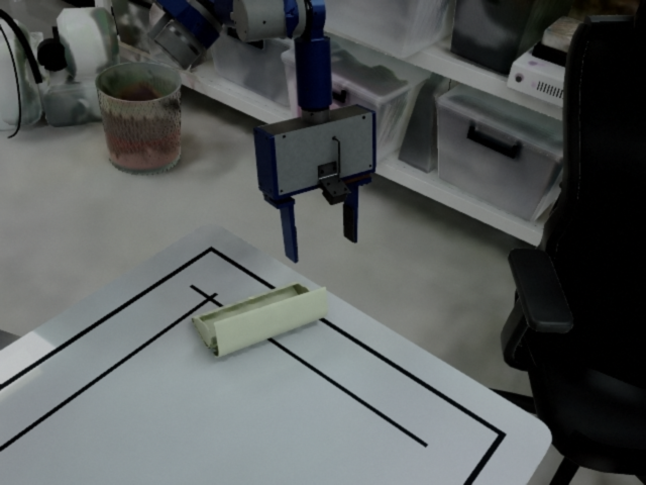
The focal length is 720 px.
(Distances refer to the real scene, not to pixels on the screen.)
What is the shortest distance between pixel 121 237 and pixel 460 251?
110.1 centimetres

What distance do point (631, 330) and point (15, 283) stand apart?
5.396 ft

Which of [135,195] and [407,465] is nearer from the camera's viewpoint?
[407,465]

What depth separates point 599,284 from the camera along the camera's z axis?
1531 mm

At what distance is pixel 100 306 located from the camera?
0.991 metres

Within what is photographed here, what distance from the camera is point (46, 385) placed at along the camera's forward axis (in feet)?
2.899

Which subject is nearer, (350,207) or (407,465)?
(407,465)

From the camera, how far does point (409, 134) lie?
7.624 ft

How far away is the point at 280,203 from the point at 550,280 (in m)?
0.693

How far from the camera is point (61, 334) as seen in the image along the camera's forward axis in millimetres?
947

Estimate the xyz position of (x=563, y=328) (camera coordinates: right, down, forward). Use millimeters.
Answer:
(432, 155, 1286)

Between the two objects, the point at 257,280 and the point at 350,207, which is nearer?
the point at 350,207

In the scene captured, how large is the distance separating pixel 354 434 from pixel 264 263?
32.4 cm

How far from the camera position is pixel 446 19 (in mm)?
2112

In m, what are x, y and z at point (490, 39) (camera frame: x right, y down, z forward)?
(0.465, -0.563, 1.994)

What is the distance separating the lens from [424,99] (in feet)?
7.299

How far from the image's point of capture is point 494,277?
2.290 m

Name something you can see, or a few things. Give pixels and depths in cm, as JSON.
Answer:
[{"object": "textured cylindrical container", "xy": [125, 107], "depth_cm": 234.5}]
